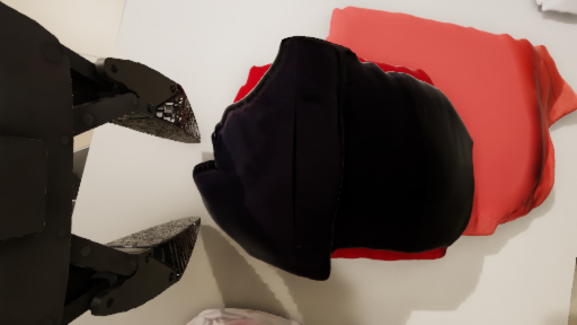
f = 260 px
Q: Guess how far the black folded shirt at pixel x=389, y=148 is from the lens.
A: 148 mm
Q: Compare the spot at pixel x=124, y=271 with the spot at pixel x=265, y=52: which one is closer to the camera?
A: the spot at pixel x=124, y=271
Q: The spot at pixel x=568, y=87 — depth?
A: 236 mm
Q: Could you check if the spot at pixel x=238, y=122 is closer to the camera than 100 mm?
A: no
Q: Please compute the straight-line distance between the black folded shirt at pixel x=389, y=148 and the spot at pixel x=124, y=271.
A: 143 mm
Q: Is the spot at pixel x=160, y=131 in excess of 87 mm from the lens?
A: yes
Q: Please identify which of the spot at pixel x=494, y=52 and the spot at pixel x=319, y=167 is nearest the camera.
A: the spot at pixel x=319, y=167
